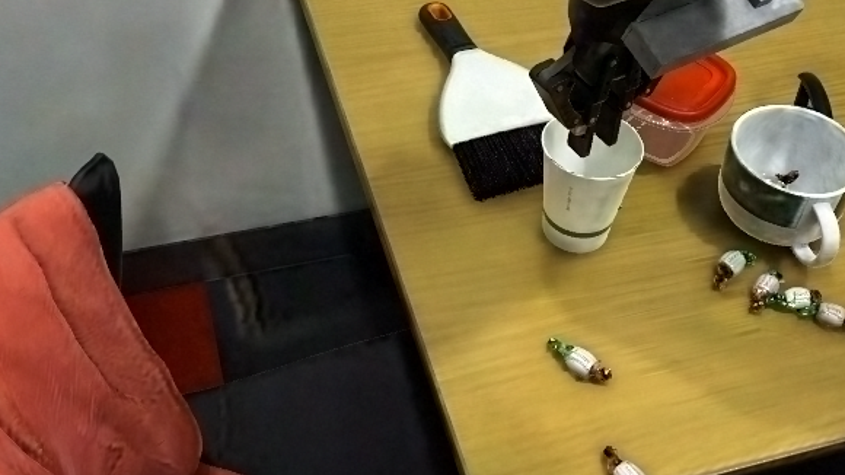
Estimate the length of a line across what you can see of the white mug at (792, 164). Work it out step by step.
Actual size ≈ 13.4 cm
Edges: (767, 241), (811, 110)
Size in the image = √((811 − 767)² + (241 − 110)²) = 138 px
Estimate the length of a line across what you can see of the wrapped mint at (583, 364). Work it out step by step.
Actual size ≈ 5.8 cm
Edges: (549, 338), (604, 380)
Size in the image = √((604 − 549)² + (380 − 338)²) = 69 px
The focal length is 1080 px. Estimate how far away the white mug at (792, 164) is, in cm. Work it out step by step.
Depth = focal length × actual size ÷ size in the image = 1080 × 13.4 ÷ 138 = 104.9 cm
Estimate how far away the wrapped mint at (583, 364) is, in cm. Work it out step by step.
Depth = focal length × actual size ÷ size in the image = 1080 × 5.8 ÷ 69 = 90.8 cm
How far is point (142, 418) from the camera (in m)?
1.01
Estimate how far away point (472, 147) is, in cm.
104.6
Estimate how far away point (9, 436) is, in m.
0.80
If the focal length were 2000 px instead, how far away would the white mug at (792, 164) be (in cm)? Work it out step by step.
Depth = focal length × actual size ÷ size in the image = 2000 × 13.4 ÷ 138 = 194.2 cm
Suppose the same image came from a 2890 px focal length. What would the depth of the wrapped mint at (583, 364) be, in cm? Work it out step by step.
Depth = focal length × actual size ÷ size in the image = 2890 × 5.8 ÷ 69 = 242.9 cm
